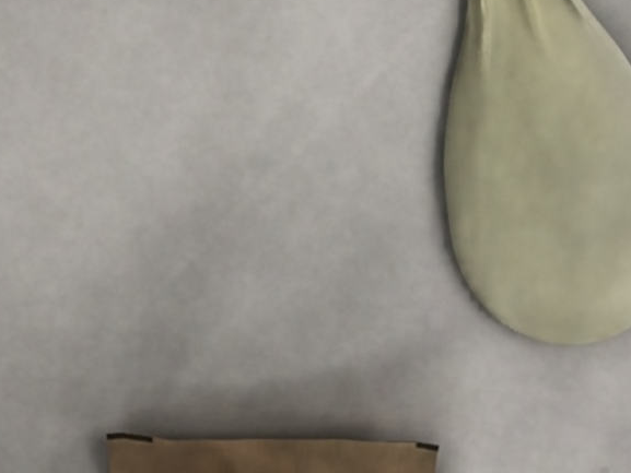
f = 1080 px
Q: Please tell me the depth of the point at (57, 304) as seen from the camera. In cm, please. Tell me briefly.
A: From the viewpoint of this photo, the point at (57, 304) is 16.1 cm away.
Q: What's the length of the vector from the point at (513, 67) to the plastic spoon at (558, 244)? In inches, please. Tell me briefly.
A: Straight-line distance, the point at (513, 67) to the plastic spoon at (558, 244): 1.0 in.
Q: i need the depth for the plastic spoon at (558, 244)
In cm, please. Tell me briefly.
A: The plastic spoon at (558, 244) sits 15.7 cm from the camera.
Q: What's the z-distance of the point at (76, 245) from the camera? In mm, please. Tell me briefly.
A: Seen from the camera, the point at (76, 245) lies at a depth of 161 mm.
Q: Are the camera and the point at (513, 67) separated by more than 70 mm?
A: yes
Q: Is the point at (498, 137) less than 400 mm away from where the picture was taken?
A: yes
